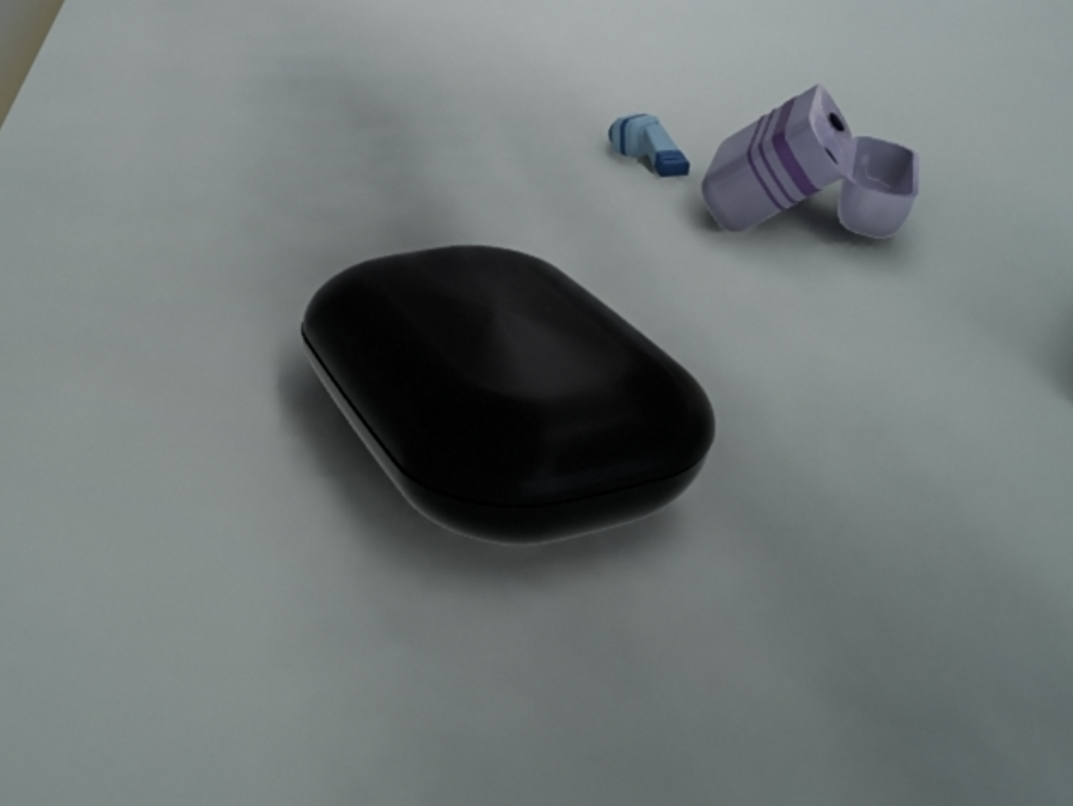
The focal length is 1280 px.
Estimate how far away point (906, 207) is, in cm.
33.1
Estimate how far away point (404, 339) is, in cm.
23.1
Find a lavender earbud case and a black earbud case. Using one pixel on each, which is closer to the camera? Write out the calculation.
Lavender earbud case: pixel (879, 183), depth ≈ 36.9 cm
Black earbud case: pixel (479, 329), depth ≈ 23.1 cm
Depths: 23.1 < 36.9
Closer to the camera: black earbud case
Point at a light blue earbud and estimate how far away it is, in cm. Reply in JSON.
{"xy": [637, 130], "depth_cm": 40.2}
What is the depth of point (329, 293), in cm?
25.5
